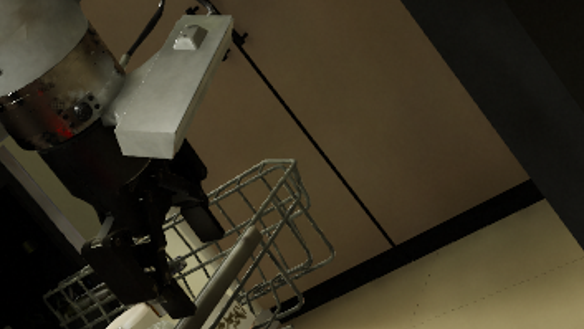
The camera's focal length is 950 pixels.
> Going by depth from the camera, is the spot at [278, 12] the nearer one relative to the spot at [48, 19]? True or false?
false
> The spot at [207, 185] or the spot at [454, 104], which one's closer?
the spot at [454, 104]
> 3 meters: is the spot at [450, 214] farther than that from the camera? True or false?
false
